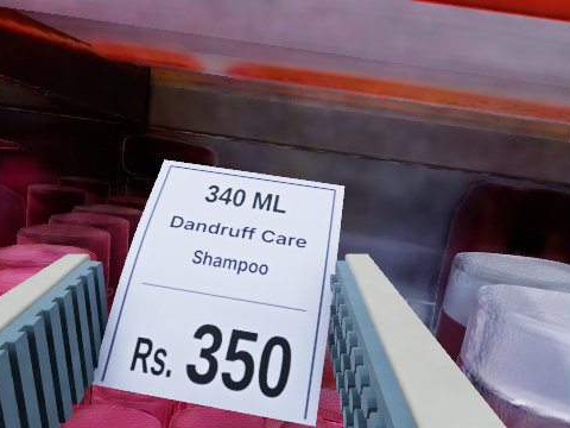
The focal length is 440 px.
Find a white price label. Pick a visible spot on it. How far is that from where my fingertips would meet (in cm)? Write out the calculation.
Where the fingertips would meet: pixel (219, 304), depth ~ 8.4 cm
White price label: pixel (222, 316), depth ~ 8.1 cm
Forward = object depth - fingertip depth = 8.1 - 8.4 = -0.3 cm
Right of the fingertips ~ 0.1 cm
Down from the fingertips ~ 0.1 cm
Straight-line distance = sqrt(forward**2 + right**2 + down**2) = sqrt((-0.3)**2 + 0.1**2 + 0.1**2) = 0.3 cm
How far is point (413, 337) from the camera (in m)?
0.05
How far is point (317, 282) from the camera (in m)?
0.08
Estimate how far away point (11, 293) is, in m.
0.07
